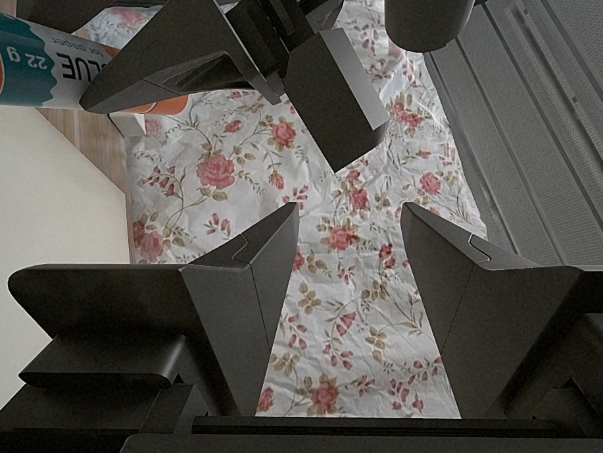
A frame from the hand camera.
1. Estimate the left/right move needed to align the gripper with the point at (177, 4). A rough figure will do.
5 centimeters left, roughly.
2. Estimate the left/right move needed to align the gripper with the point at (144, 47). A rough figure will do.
7 centimeters left, roughly.
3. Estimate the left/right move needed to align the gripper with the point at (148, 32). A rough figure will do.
7 centimeters left, roughly.
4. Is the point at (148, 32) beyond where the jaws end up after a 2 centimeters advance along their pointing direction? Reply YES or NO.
NO.
